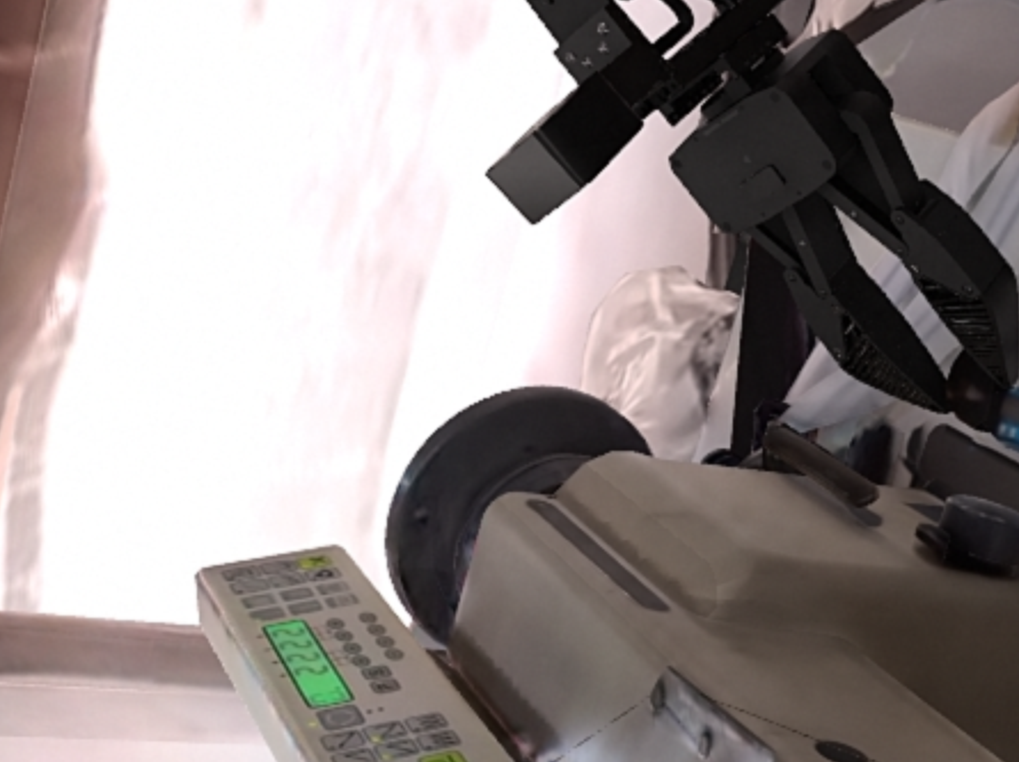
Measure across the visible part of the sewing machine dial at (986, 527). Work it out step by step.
Physical size: about 3.2 cm
Endpoints: (972, 571), (994, 503)
Size in pixels = sqrt((994 - 972)^2 + (571 - 503)^2) = 71 px
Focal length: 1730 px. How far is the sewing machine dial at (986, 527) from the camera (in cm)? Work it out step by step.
Depth = focal length * physical size / size in pixels = 1730 * 3.2 / 71 = 78.0 cm
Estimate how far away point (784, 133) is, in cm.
71.1
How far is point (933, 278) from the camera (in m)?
0.73
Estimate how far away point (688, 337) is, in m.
1.42
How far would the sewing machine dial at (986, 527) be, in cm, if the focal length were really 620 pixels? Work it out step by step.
Depth = focal length * physical size / size in pixels = 620 * 3.2 / 71 = 27.9 cm
